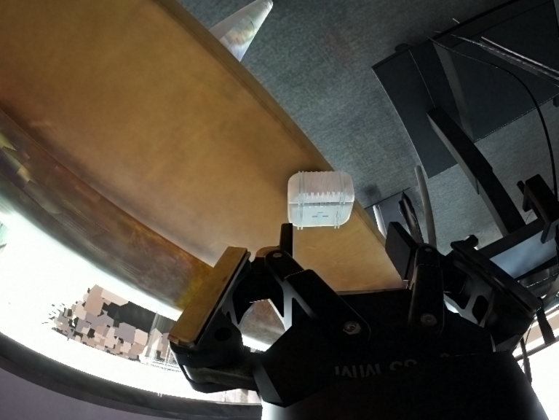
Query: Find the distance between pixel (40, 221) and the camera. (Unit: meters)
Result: Approximately 0.139 meters
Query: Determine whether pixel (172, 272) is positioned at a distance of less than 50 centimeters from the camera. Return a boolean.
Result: True
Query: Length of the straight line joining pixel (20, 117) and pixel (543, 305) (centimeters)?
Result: Approximately 63.1 centimeters
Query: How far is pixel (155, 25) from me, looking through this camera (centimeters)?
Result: Approximately 10.8 centimeters
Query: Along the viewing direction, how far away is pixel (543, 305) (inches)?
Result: Approximately 8.0 inches
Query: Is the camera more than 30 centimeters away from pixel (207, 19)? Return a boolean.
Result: True
